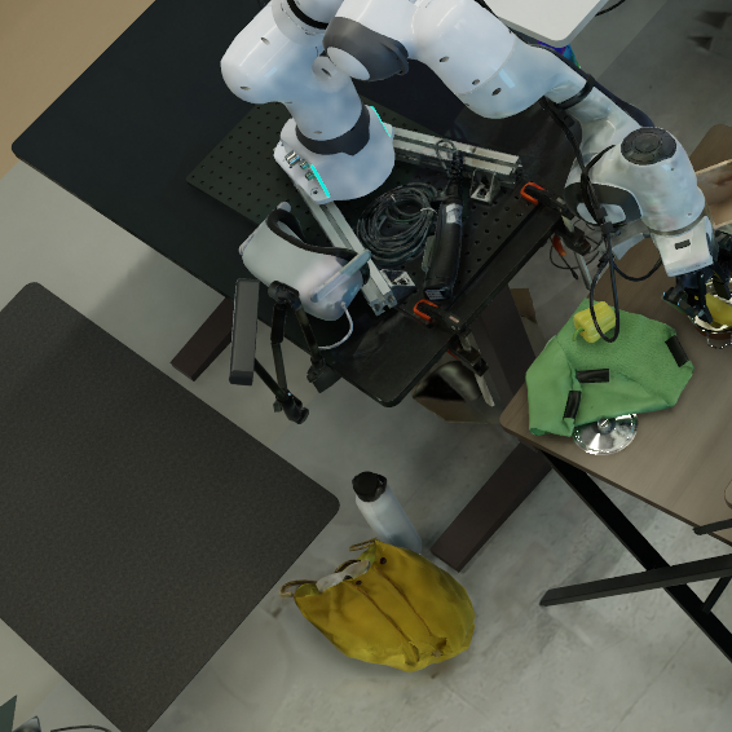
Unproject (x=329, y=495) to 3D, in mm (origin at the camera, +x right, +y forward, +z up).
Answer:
(-75, 3348, -264)

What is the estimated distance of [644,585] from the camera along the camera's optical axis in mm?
2599

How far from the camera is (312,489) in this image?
11.047 feet

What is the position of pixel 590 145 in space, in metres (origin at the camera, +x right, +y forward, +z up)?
(0.311, 2.315, 0.307)

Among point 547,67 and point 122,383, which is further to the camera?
point 122,383

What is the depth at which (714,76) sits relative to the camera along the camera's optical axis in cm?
362.8

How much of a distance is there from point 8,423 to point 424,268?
4.642 ft

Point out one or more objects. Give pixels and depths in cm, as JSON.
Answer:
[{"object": "headset", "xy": [323, 282], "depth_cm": 255.4}, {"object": "green towel", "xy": [621, 380], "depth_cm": 248.1}, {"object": "black cylinder", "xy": [449, 216], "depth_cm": 265.7}, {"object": "silver pot lid", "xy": [602, 433], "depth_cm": 244.6}]

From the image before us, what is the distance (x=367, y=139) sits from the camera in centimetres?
267.5

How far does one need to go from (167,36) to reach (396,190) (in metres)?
0.688

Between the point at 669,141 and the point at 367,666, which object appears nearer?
the point at 669,141

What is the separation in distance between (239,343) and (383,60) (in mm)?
445

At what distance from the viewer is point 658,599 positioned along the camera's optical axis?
304.5 centimetres

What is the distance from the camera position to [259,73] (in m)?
2.440

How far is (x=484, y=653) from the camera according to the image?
10.117 ft

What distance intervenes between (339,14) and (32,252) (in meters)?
1.931

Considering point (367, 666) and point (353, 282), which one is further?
point (367, 666)

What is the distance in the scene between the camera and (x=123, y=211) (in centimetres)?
296.1
